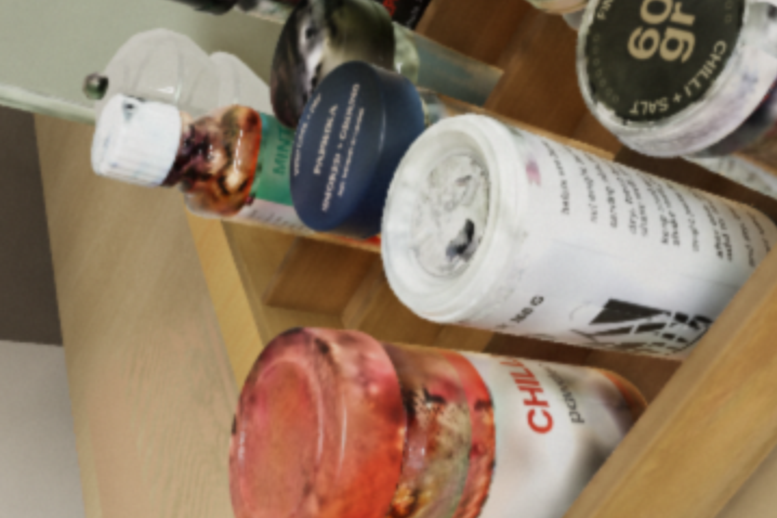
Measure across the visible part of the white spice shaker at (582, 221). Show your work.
Actual size ~ 4.7 cm
Endpoints: (544, 339), (604, 158)
Apparent size = sqrt((604 - 544)**2 + (339 - 158)**2) = 191 px
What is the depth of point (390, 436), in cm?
22.7
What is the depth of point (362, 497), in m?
0.222
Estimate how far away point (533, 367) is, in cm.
28.0
